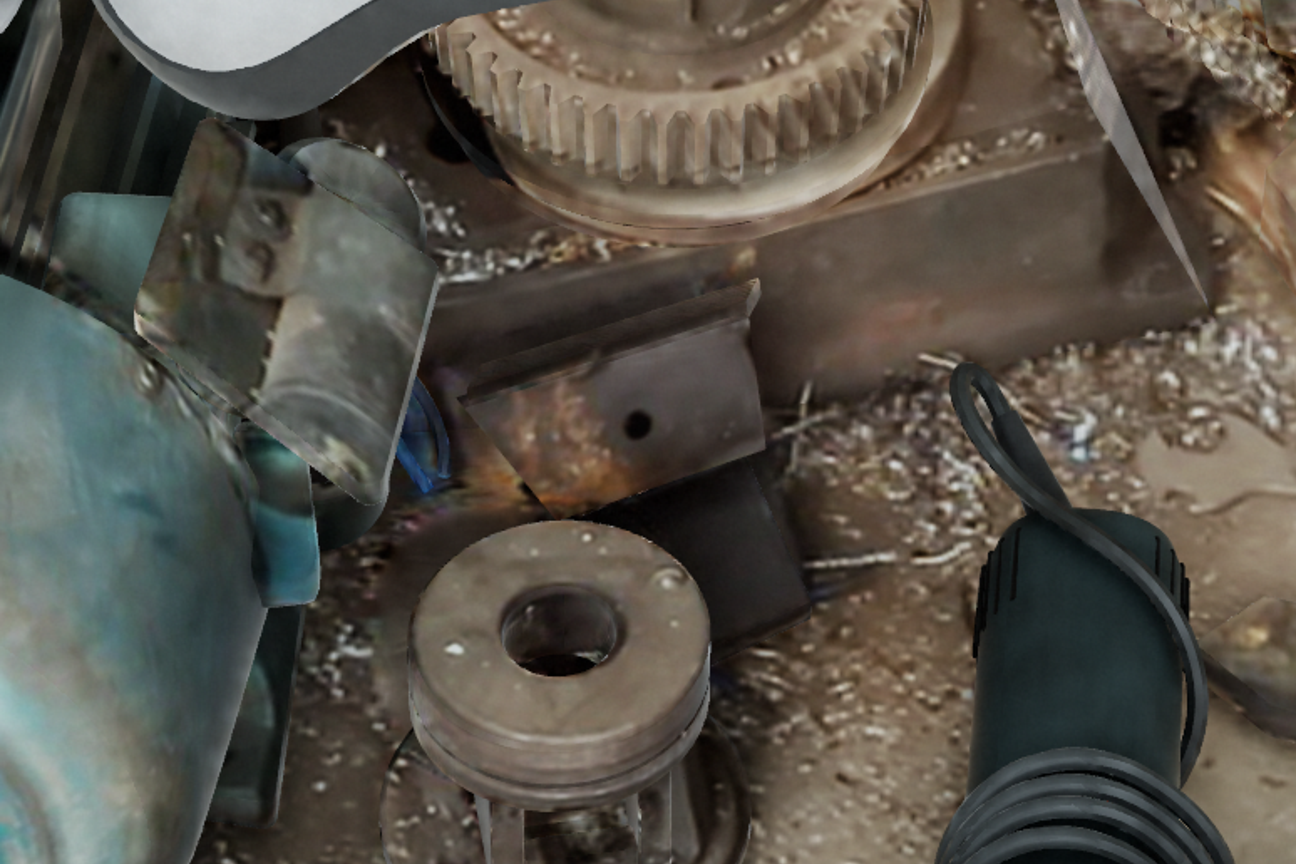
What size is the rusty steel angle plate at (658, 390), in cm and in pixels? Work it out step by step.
Actual size ≈ 8.5 cm
Edges: (499, 448), (755, 368)
Size in the image = √((755 − 499)² + (448 − 368)²) = 268 px
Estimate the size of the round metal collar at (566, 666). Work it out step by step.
Actual size ≈ 8.8 cm
Edges: (408, 666), (709, 666)
Size in the image = 709 − 408 = 301 px
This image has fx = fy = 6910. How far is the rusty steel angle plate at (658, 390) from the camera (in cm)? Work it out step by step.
Distance from the camera = focal length × actual size ÷ size in the image = 6910 × 8.5 ÷ 268 = 219.2 cm
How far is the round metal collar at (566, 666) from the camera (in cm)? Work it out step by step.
Distance from the camera = focal length × actual size ÷ size in the image = 6910 × 8.8 ÷ 301 = 202.0 cm
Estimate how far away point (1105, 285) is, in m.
2.233
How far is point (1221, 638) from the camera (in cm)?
213.5
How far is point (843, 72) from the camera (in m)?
2.111
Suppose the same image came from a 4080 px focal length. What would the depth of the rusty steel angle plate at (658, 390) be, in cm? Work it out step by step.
Distance from the camera = focal length × actual size ÷ size in the image = 4080 × 8.5 ÷ 268 = 129.4 cm
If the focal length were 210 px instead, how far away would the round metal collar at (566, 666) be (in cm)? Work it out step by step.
Distance from the camera = focal length × actual size ÷ size in the image = 210 × 8.8 ÷ 301 = 6.1 cm
